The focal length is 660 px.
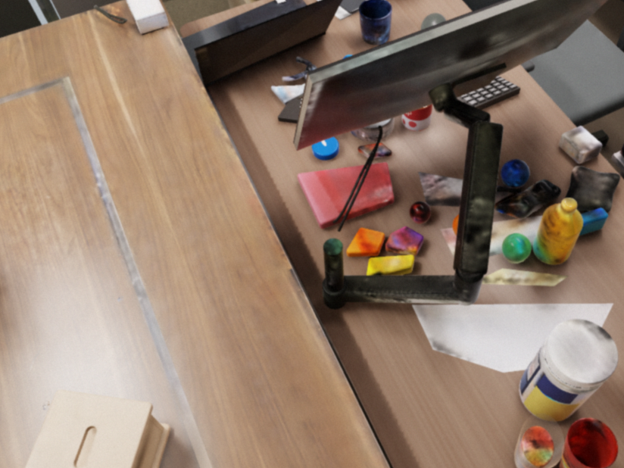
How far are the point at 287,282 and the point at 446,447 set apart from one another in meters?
0.400

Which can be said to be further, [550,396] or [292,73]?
[292,73]

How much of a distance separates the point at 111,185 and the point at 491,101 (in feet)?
2.859

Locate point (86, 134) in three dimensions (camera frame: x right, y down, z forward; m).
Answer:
(-0.483, -0.216, 1.448)

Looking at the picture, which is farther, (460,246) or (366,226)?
(366,226)

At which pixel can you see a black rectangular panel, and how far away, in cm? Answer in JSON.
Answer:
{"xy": [235, 48], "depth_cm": 153.5}

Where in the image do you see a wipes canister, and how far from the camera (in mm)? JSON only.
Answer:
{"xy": [556, 366], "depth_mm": 988}

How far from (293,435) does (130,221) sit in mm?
536

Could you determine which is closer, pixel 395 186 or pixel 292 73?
pixel 395 186

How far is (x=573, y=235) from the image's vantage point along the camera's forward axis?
3.975 feet

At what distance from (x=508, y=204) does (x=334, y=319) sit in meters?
0.435

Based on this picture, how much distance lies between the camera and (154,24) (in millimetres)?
1593

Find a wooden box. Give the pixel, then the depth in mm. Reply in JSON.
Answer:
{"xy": [74, 466], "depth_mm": 959}

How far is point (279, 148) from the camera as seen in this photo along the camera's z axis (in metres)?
1.532

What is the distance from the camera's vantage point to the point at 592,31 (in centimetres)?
200.5

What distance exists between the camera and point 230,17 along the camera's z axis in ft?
5.892

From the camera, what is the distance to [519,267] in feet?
4.298

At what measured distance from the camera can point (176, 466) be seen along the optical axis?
3.464ft

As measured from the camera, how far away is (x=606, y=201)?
52.71 inches

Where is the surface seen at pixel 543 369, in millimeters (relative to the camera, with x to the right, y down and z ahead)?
(367, 215, 1034)
